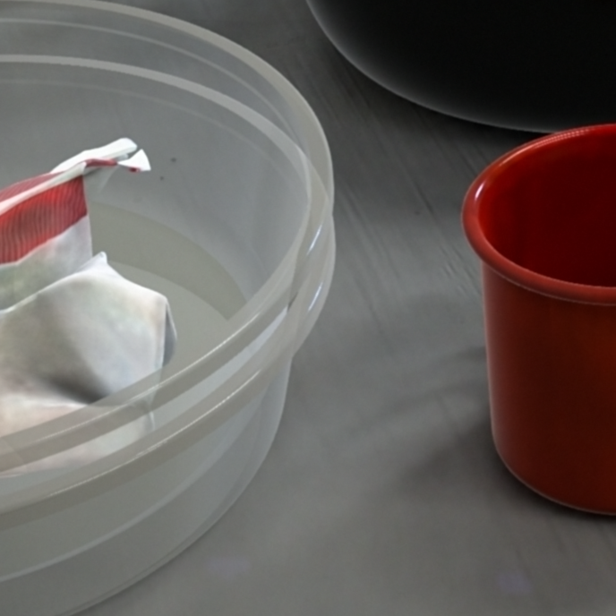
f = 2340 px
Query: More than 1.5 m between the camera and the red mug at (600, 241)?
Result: no
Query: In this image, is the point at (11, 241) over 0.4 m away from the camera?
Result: yes
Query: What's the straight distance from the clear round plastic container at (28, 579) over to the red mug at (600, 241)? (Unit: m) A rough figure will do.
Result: approx. 0.20 m
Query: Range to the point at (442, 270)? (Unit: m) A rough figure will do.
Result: approx. 0.77 m
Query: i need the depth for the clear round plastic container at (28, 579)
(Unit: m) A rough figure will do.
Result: approx. 0.62 m
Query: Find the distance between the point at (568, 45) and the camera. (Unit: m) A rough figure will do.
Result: approx. 0.79 m
